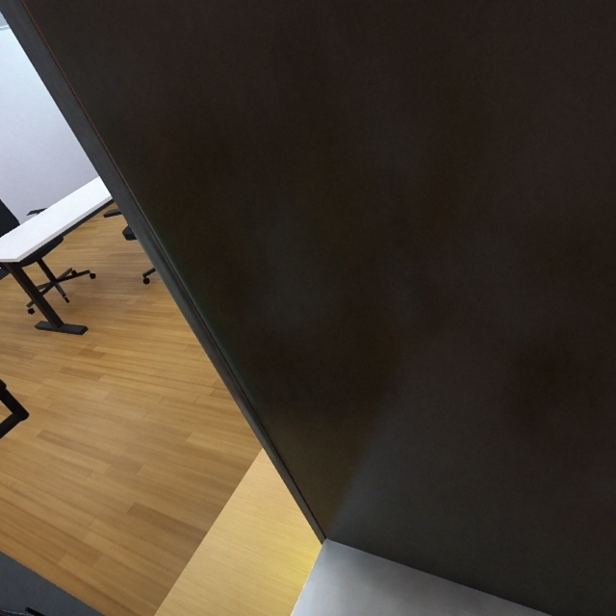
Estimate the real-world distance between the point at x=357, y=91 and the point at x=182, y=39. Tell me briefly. Best guess: 5.1 inches.
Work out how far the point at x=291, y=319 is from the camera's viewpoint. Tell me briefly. 18.8 inches from the camera.
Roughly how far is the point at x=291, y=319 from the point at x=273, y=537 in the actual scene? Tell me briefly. Somewhere around 62.1 inches.
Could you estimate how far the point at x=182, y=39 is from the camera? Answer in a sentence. The camera is 13.2 inches from the point at x=182, y=39.
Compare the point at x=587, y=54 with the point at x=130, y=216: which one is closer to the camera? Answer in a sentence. It looks like the point at x=587, y=54 is nearer.
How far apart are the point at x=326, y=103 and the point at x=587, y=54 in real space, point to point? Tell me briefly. Looks like 5.8 inches.
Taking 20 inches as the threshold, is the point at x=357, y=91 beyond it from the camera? No
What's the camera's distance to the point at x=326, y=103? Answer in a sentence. Its depth is about 12.5 inches.
